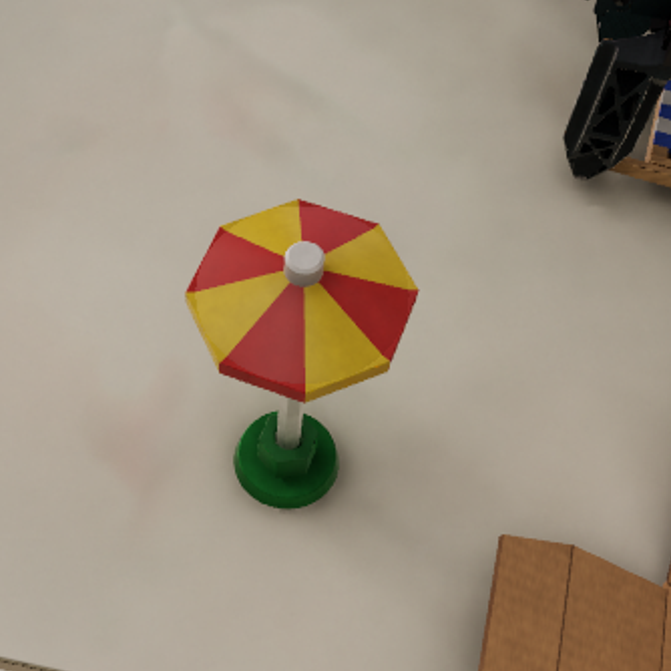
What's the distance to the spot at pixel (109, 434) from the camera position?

39.8 cm

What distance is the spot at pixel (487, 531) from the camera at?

38.9 cm

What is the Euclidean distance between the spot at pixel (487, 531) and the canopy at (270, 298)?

15.3 cm

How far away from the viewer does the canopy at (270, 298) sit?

28.8 cm

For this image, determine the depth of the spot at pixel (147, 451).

39.5 cm

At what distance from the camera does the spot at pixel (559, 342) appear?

43.8 cm

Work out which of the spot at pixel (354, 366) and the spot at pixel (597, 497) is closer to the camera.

The spot at pixel (354, 366)

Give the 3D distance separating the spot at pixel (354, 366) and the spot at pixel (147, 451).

14.1 cm

